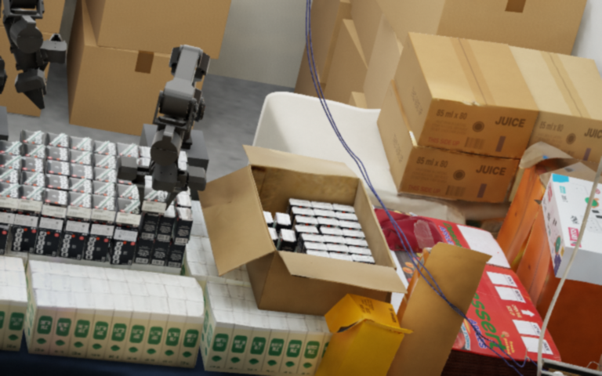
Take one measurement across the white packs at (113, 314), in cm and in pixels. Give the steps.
True size ≈ 20.4 cm
Edges: (109, 361), (117, 268)
Apparent size = √((117 − 109)² + (361 − 268)²) = 93 px
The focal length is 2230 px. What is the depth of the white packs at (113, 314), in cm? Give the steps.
Distance = focal length × true size ÷ apparent size = 2230 × 20.4 ÷ 93 = 489.2 cm
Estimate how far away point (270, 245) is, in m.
4.68
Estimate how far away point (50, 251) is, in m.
4.70
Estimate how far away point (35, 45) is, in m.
4.65
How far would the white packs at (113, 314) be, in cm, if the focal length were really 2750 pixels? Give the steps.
Distance = focal length × true size ÷ apparent size = 2750 × 20.4 ÷ 93 = 603.2 cm
